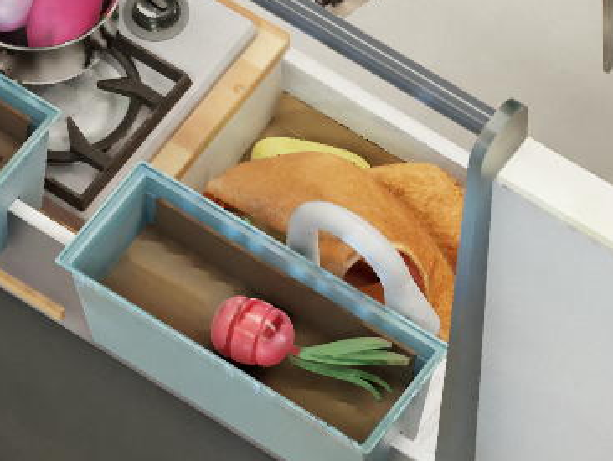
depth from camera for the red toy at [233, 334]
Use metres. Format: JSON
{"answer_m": 2.85}

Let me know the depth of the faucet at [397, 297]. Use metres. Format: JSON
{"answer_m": 2.84}

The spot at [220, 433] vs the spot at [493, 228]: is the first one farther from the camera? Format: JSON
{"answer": true}

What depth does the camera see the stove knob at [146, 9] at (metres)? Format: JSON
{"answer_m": 3.14}

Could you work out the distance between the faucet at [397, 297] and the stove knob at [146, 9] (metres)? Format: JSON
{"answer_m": 0.41}

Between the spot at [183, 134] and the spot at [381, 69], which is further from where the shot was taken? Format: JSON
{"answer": "spot at [183, 134]"}

